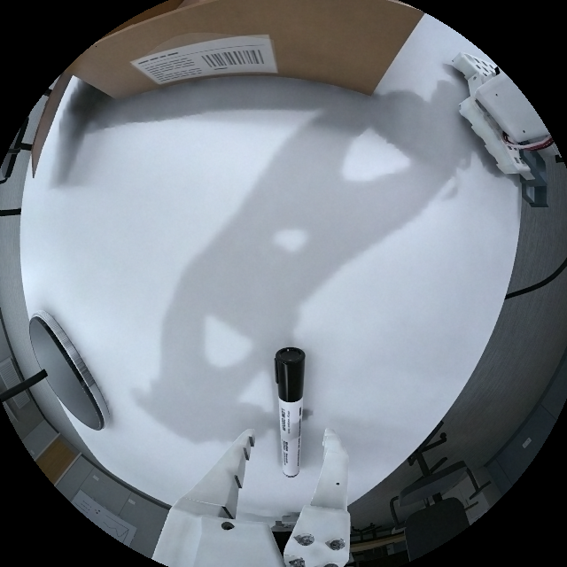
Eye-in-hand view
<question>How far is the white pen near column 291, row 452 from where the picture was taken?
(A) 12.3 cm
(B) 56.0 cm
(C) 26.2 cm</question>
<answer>A</answer>
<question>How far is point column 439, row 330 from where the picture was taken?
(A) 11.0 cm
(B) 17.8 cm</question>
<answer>A</answer>
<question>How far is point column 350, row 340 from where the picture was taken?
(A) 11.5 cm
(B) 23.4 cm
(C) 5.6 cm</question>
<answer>A</answer>
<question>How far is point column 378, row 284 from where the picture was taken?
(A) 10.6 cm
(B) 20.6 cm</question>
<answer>A</answer>
